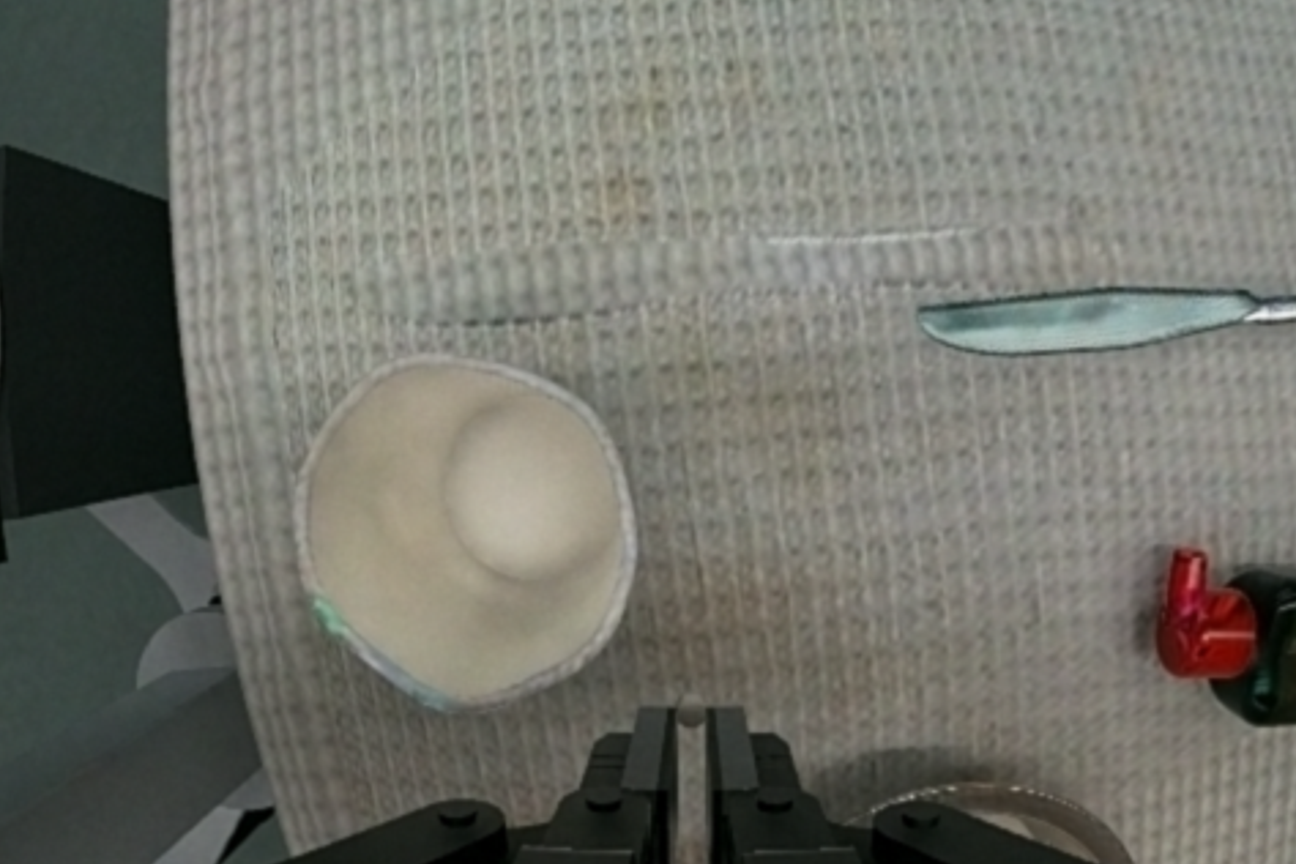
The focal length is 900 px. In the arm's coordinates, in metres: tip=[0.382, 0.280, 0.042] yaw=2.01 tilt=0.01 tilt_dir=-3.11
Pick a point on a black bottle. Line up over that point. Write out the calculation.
Black bottle: pixel (1289, 679)
Spot straight below the gripper: (693, 615)
Error right in the picture ≈ 0.183 m
Error up in the picture ≈ -0.019 m
Picture right, in the arm's axes = (cos(yaw), sin(yaw)) = (cos(2.01), sin(2.01)) = (-0.425, 0.905)
Picture up, in the arm's axes = (-sin(yaw), cos(yaw)) = (-0.905, -0.425)
Move = error right × picture right + error up × picture up = 0.183 × (-0.425, 0.905) + (-0.019) × (-0.905, -0.425) = (-0.061, 0.174) m
Target = tip + move = (0.382, 0.280) + (-0.061, 0.174) = (0.321, 0.454) m
Distance to move = √((-0.061)² + 0.174²) = 0.184 m
Already lined up (within 0.02 m)? 0.184 ≥ 0.02, so no
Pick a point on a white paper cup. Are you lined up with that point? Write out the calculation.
White paper cup: pixel (496, 518)
Spot straight below the gripper: (693, 615)
Error right in the picture ≈ -0.057 m
Error up in the picture ≈ 0.029 m
Picture right, in the arm's axes = (cos(yaw), sin(yaw)) = (cos(2.01), sin(2.01)) = (-0.425, 0.905)
Picture up, in the arm's axes = (-sin(yaw), cos(yaw)) = (-0.905, -0.425)
Move = error right × picture right + error up × picture up = -0.057 × (-0.425, 0.905) + 0.029 × (-0.905, -0.425) = (-0.002, -0.064) m
Target = tip + move = (0.382, 0.280) + (-0.002, -0.064) = (0.380, 0.216) m
Distance to move = √((-0.002)² + (-0.064)²) = 0.064 m
Lined up (within 0.02 m)? 0.064 ≥ 0.02, so no
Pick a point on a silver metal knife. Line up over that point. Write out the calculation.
Silver metal knife: pixel (1097, 329)
Spot straight below the gripper: (693, 615)
Error right in the picture ≈ 0.123 m
Error up in the picture ≈ 0.087 m
Picture right, in the arm's axes = (cos(yaw), sin(yaw)) = (cos(2.01), sin(2.01)) = (-0.425, 0.905)
Picture up, in the arm's axes = (-sin(yaw), cos(yaw)) = (-0.905, -0.425)
Move = error right × picture right + error up × picture up = 0.123 × (-0.425, 0.905) + 0.087 × (-0.905, -0.425) = (-0.131, 0.074) m
Target = tip + move = (0.382, 0.280) + (-0.131, 0.074) = (0.251, 0.354) m
Distance to move = √((-0.131)² + 0.074²) = 0.150 m
Already lined up (within 0.02 m)? 0.150 ≥ 0.02, so no
